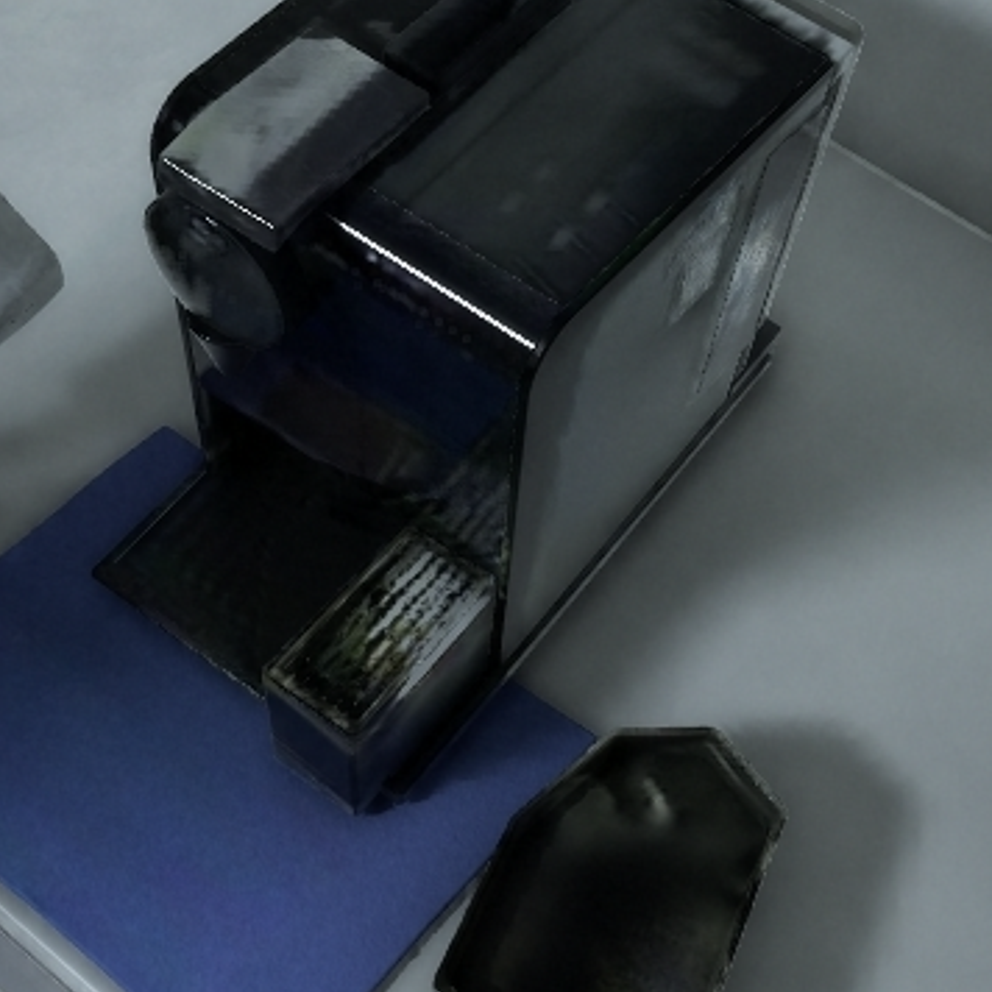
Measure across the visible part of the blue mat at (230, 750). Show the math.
Physical size ≈ 24.9 cm
Opposite edges: (6, 551), (428, 927)
Size in pixels = √((428 - 6)² + (927 - 551)²) = 565 px
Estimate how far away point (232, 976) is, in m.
0.70
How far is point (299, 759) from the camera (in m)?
0.72
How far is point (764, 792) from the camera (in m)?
0.70
